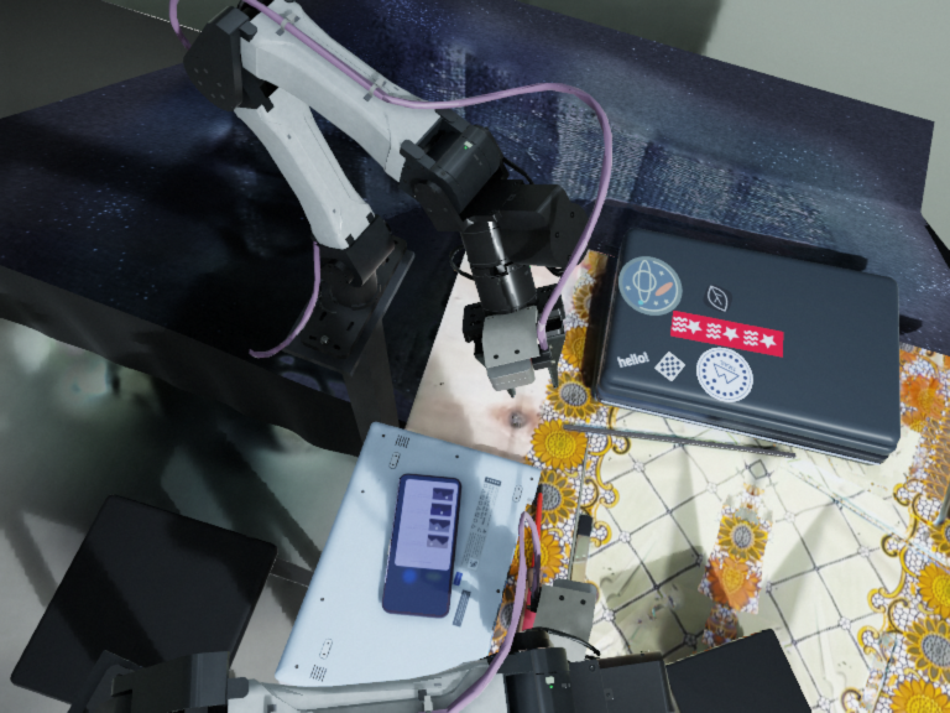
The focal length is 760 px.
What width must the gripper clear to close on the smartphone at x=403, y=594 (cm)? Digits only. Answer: 7.9
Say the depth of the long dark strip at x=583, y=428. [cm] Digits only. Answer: 99.6
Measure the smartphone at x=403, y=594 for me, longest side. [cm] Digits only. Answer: 16.5
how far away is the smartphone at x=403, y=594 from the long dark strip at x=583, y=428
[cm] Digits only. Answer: 31.0
